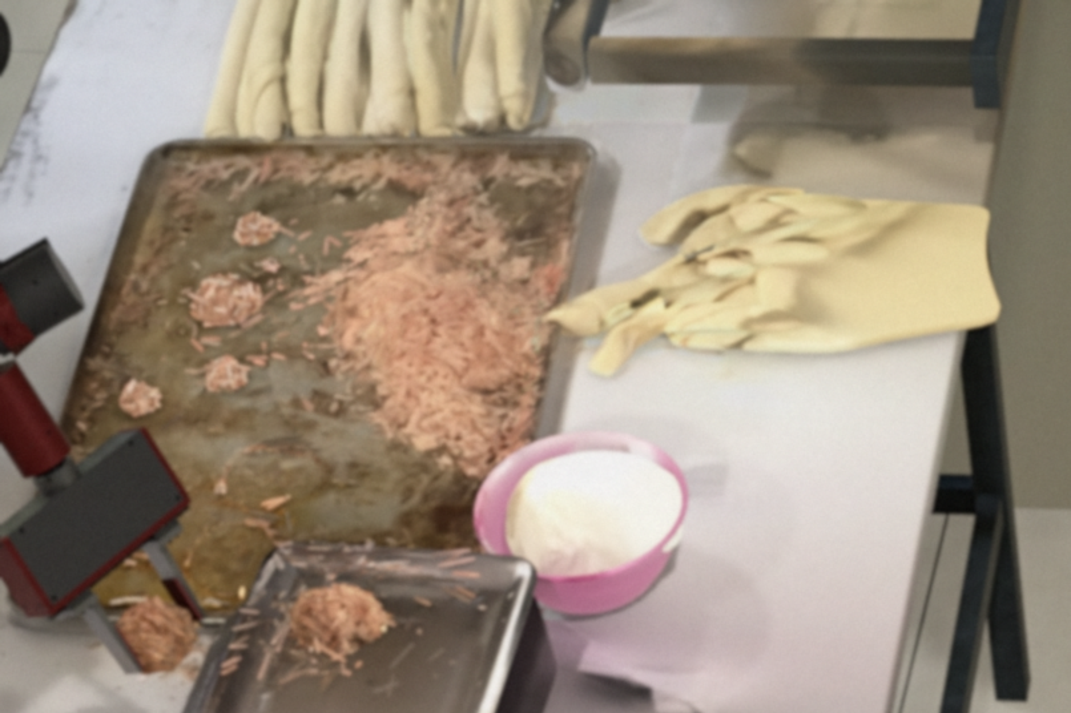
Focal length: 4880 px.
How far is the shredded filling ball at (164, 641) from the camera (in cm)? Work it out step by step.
Real size: about 6.1 cm
Opposite edges: (130, 607), (183, 661)
Size in pixels = sqrt((183 - 130)^2 + (661 - 607)^2) = 76 px
Depth = focal length * real size / size in pixels = 4880 * 6.1 / 76 = 391.7 cm
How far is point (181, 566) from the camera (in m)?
4.238
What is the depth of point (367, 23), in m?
4.673
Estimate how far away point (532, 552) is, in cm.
410.9
